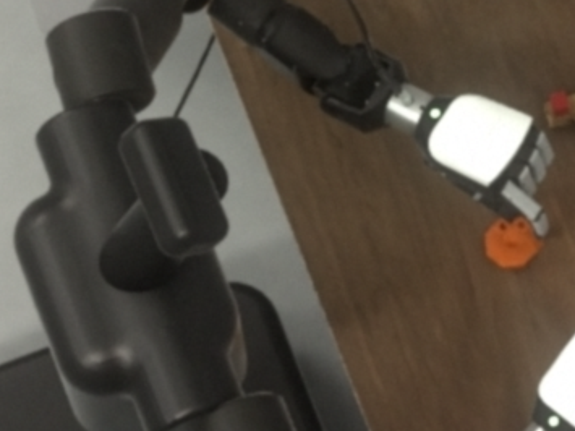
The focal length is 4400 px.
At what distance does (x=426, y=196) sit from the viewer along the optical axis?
4.61 meters

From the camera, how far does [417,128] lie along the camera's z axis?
14.616 feet

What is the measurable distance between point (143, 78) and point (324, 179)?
0.43 m

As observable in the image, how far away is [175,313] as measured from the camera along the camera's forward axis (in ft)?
13.59

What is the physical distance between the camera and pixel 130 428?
4306 mm

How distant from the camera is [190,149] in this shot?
3.98m

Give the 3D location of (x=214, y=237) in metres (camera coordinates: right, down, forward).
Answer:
(-0.066, 0.020, 3.963)

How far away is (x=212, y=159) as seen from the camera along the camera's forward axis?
4003 mm

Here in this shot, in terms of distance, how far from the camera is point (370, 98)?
14.670 ft

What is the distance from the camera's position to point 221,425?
161.88 inches

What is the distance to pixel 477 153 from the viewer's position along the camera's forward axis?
4.41m

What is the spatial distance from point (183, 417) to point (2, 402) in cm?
103.3

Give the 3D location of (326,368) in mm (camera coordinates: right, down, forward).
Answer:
(47, 185, 5332)

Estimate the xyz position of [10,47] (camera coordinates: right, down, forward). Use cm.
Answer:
(-34.4, -20.8, 546.7)
